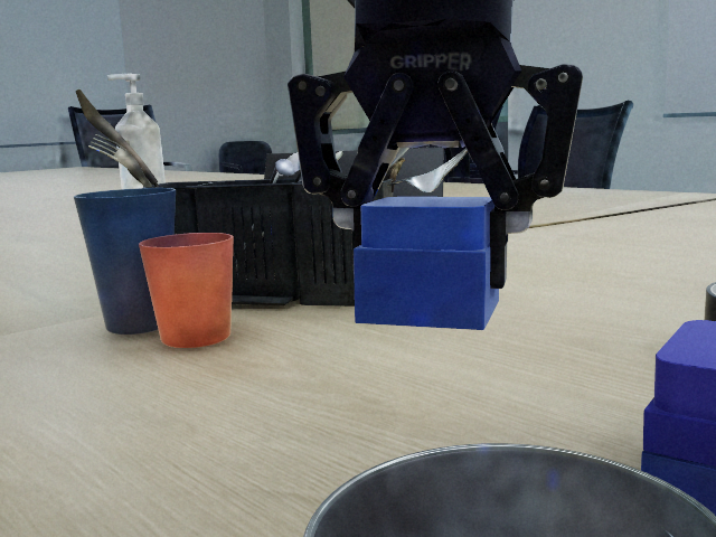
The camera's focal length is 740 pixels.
How much more distant from the viewpoint is the spot at (130,114) than the blue block near (394,278)? Tell me briefly.
136.1cm.
How much more distant from the viewpoint is the spot at (546,292) than the orange cup near (190,294)? Tell me briefly.
14.9cm.
Work out which of the spot at (212,210) and the spot at (537,499) is closer to the camera. Tell me briefly.
Should be the spot at (537,499).
